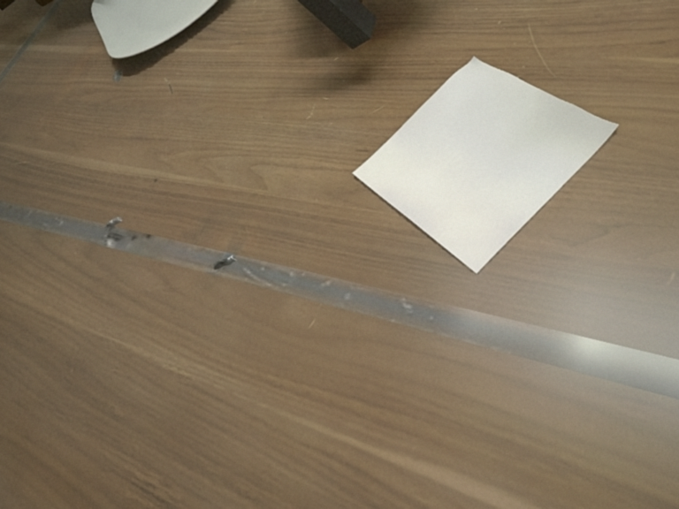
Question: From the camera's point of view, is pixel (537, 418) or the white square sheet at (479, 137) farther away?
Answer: The white square sheet at (479, 137).

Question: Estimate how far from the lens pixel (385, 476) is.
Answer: 13.5 inches.

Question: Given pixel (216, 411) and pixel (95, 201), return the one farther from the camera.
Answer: Pixel (95, 201).

